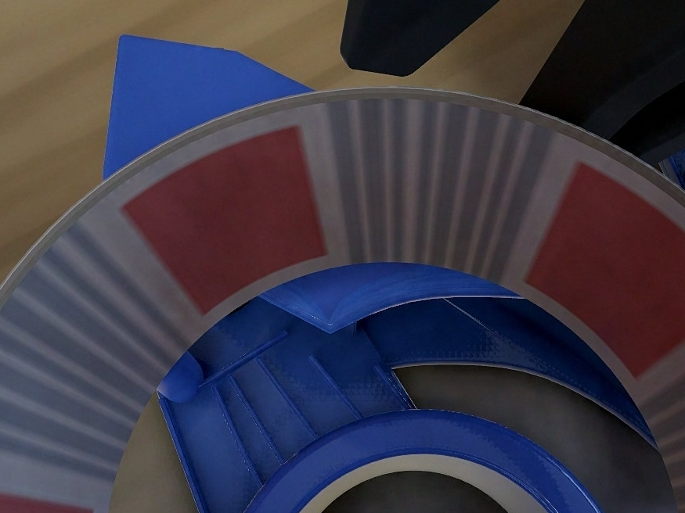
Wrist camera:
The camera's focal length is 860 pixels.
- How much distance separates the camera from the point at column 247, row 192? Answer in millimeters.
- I'd estimate 95 millimeters.
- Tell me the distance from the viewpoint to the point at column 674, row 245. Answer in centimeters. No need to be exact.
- Roughly 8 centimeters.
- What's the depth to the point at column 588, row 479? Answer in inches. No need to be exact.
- Close to 8 inches.
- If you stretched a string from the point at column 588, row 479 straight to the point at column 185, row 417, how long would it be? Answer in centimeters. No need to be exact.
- About 9 centimeters apart.
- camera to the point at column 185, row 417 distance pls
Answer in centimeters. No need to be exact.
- Somewhere near 20 centimeters.
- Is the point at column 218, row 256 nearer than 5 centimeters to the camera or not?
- no
